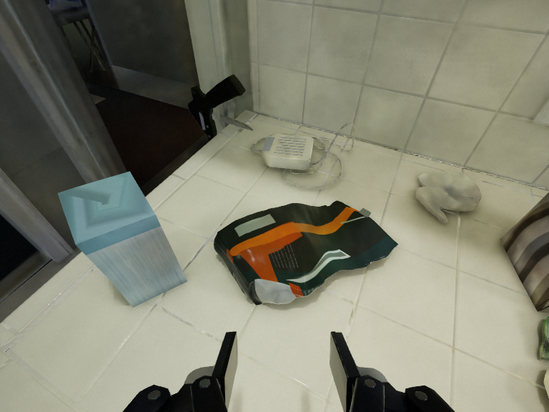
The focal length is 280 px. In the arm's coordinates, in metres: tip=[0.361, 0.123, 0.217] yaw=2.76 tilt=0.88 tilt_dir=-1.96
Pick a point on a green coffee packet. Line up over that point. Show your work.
Green coffee packet: at (302, 257)
Spot straight below the gripper: (278, 395)
Offset right in the image ≈ 0.028 m
Offset up in the image ≈ 0.129 m
Image right, in the arm's axes = (cos(yaw), sin(yaw)) = (cos(2.76), sin(2.76)) = (-0.928, 0.372)
Image up, in the arm's axes = (-sin(yaw), cos(yaw)) = (-0.372, -0.928)
Move = offset right · image right + offset up · image up = 0.028 · (-0.928, 0.372) + 0.129 · (-0.372, -0.928) = (-0.074, -0.109) m
Target = tip + move = (0.361, 0.123) + (-0.074, -0.109) = (0.287, 0.014) m
Length of the move = √((-0.074)² + (-0.109)²) = 0.132 m
Lined up before moving (within 0.02 m)? 0.132 ≥ 0.02, so no
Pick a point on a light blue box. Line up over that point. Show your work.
Light blue box: at (116, 244)
Spot straight below the gripper: (278, 395)
Offset right in the image ≈ -0.154 m
Offset up in the image ≈ 0.100 m
Image right, in the arm's axes = (cos(yaw), sin(yaw)) = (cos(2.76), sin(2.76)) = (-0.928, 0.372)
Image up, in the arm's axes = (-sin(yaw), cos(yaw)) = (-0.372, -0.928)
Move = offset right · image right + offset up · image up = -0.154 · (-0.928, 0.372) + 0.100 · (-0.372, -0.928) = (0.106, -0.150) m
Target = tip + move = (0.361, 0.123) + (0.106, -0.150) = (0.467, -0.027) m
Length of the move = √(0.106² + (-0.150)²) = 0.184 m
Lined up before moving (within 0.02 m)? 0.184 ≥ 0.02, so no
